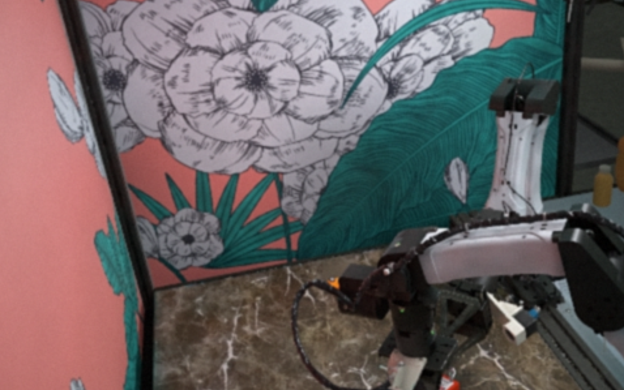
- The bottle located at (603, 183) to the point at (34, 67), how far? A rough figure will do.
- 4 feet.
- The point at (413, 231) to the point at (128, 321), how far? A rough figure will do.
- 2 feet.
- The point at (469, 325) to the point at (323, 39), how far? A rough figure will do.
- 2 feet.
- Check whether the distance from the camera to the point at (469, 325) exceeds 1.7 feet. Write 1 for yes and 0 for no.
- 1
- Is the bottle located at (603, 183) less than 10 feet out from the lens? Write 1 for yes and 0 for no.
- 1
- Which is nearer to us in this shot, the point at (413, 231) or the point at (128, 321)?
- The point at (413, 231).
